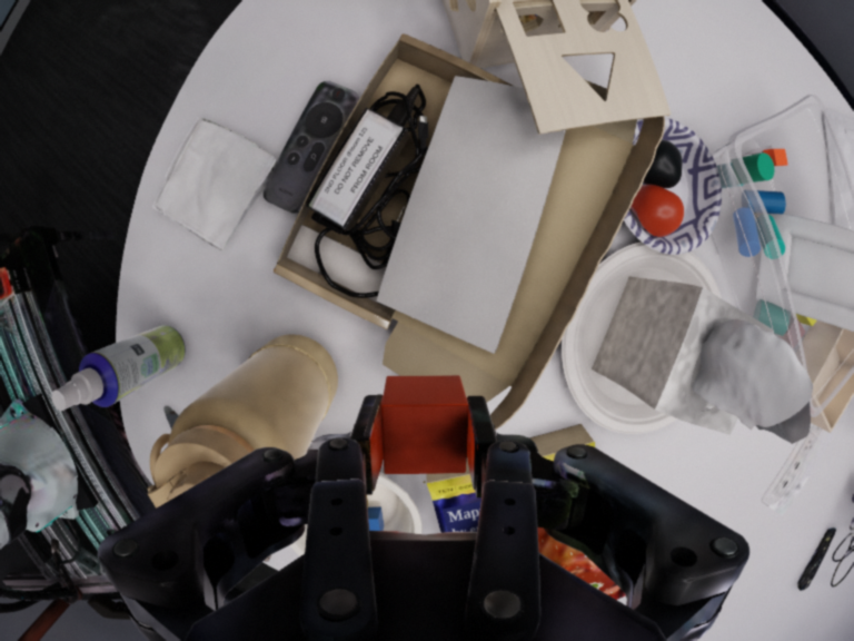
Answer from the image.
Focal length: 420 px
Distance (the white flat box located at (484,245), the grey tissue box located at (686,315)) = 188 mm
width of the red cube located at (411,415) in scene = 30 mm
